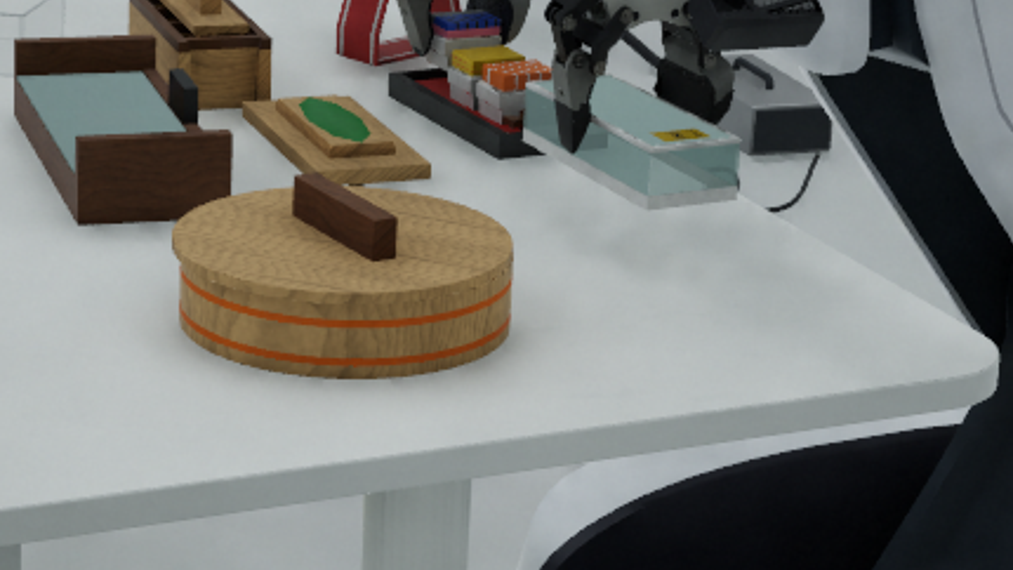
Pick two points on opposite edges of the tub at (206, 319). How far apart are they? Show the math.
Physical size ≈ 16.9 cm
Edge pixels: (179, 321), (511, 318)
Size in the image = √((511 − 179)² + (321 − 318)²) = 332 px
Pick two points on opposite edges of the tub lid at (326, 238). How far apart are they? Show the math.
Physical size ≈ 17.7 cm
Edge pixels: (175, 223), (513, 257)
Size in the image = √((513 − 175)² + (257 − 223)²) = 340 px
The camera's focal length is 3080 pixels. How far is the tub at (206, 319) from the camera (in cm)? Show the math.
Distance from the camera = focal length × physical size ÷ size in the image = 3080 × 16.9 ÷ 332 = 156.8 cm
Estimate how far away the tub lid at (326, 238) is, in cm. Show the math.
Distance from the camera = focal length × physical size ÷ size in the image = 3080 × 17.7 ÷ 340 = 160.3 cm
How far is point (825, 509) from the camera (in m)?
2.296
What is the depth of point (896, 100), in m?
2.162
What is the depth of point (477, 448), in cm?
145.5
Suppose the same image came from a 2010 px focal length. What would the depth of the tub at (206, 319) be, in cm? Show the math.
Distance from the camera = focal length × physical size ÷ size in the image = 2010 × 16.9 ÷ 332 = 102.3 cm
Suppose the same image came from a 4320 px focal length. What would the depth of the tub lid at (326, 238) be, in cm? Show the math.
Distance from the camera = focal length × physical size ÷ size in the image = 4320 × 17.7 ÷ 340 = 224.9 cm
